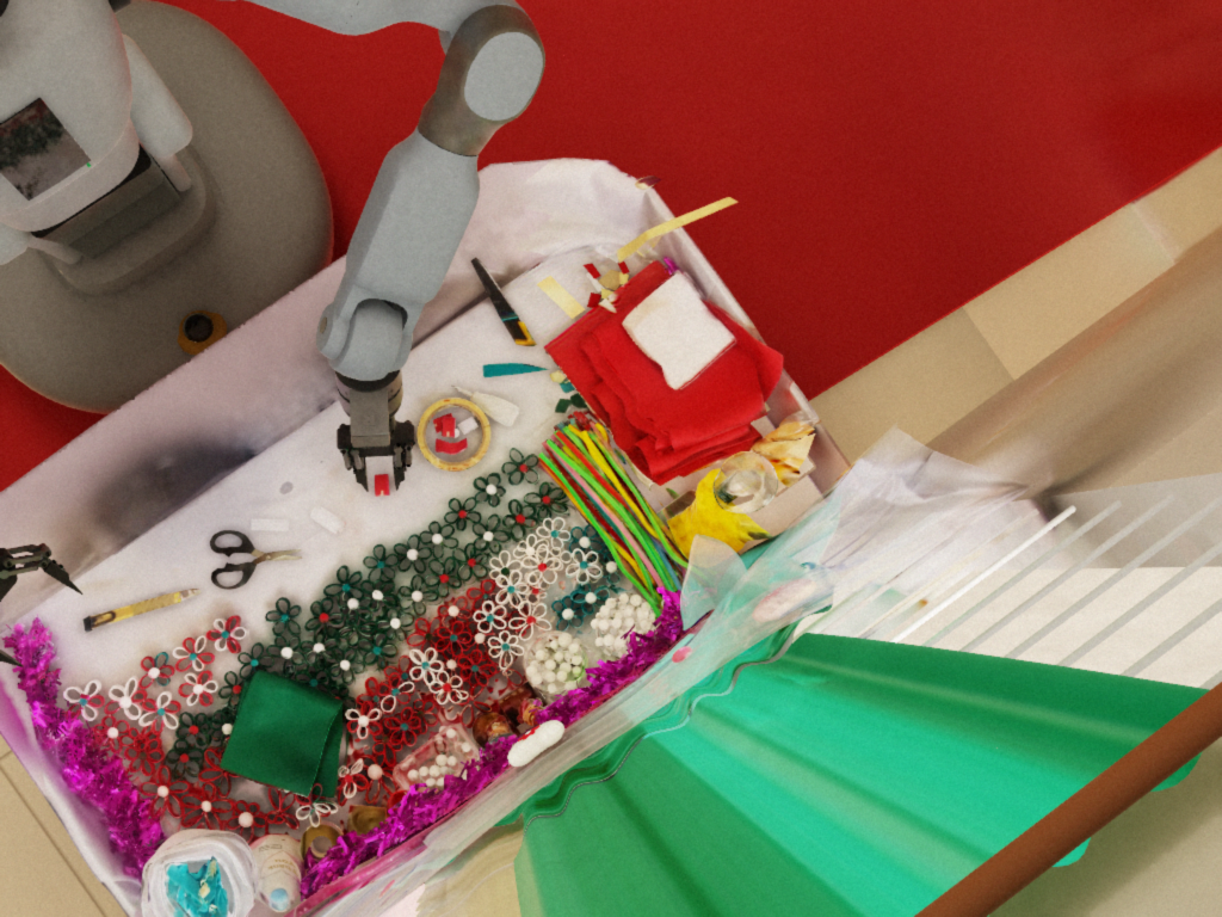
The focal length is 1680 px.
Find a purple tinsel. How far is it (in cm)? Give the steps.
Position in the image: (29, 657)
Opposite edges: (54, 759), (104, 729)
Span in pixels = sqrt((104 - 54)^2 + (759 - 729)^2) = 58 px
Real span: about 6.9 cm
Distance = focal length * real span / span in pixels = 1680 * 6.9 / 58 = 199.9 cm
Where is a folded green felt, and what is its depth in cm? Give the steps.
Position in the image: (294, 731)
Opposite edges: (234, 719), (340, 749)
Span in pixels = sqrt((340 - 234)^2 + (749 - 719)^2) = 110 px
Real span: about 13.3 cm
Distance = focal length * real span / span in pixels = 1680 * 13.3 / 110 = 203.1 cm
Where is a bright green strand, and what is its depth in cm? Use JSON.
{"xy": [661, 571], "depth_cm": 207.6}
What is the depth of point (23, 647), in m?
2.052
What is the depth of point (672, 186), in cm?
277.0
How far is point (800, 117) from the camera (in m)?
2.798
